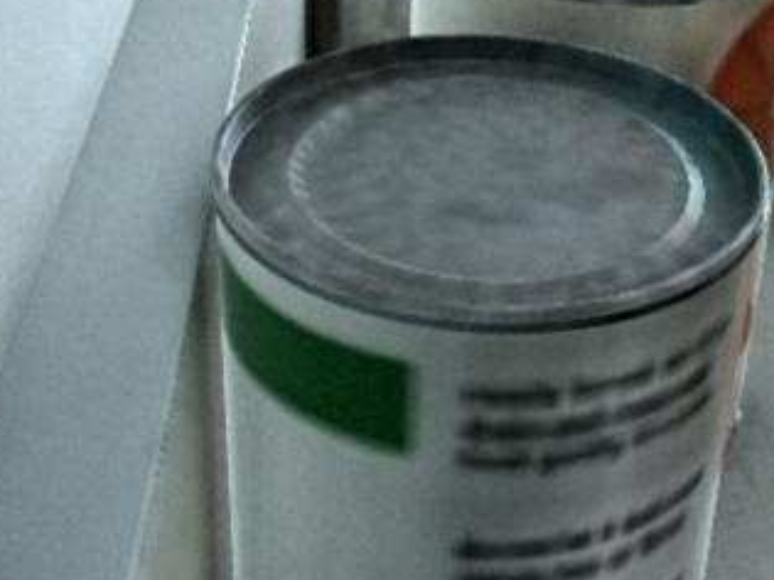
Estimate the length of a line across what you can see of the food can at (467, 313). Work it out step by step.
True span ~ 6.6 cm
Opposite edges: (221, 313), (746, 313)
Span in the image = 746 - 221 = 525 px
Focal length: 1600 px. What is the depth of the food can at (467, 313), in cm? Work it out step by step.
Depth = focal length * true span / span in the image = 1600 * 6.6 / 525 = 20.1 cm
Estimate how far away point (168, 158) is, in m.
0.226
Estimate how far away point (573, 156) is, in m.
0.217
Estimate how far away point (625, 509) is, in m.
0.202
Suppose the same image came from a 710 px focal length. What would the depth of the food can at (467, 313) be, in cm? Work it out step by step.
Depth = focal length * true span / span in the image = 710 * 6.6 / 525 = 8.9 cm
